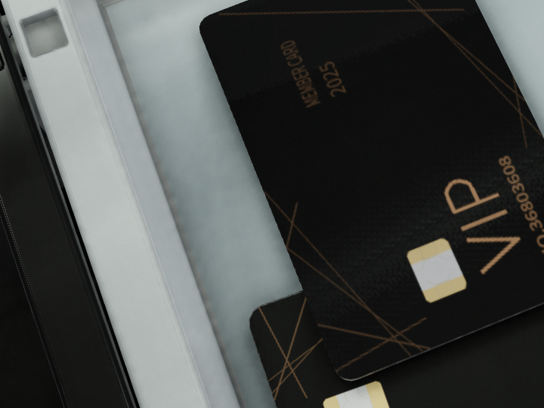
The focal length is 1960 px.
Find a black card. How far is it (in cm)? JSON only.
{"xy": [416, 106], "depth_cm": 38.6}
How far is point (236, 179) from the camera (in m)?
0.394
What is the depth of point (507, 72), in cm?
38.8
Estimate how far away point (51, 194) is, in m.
0.315
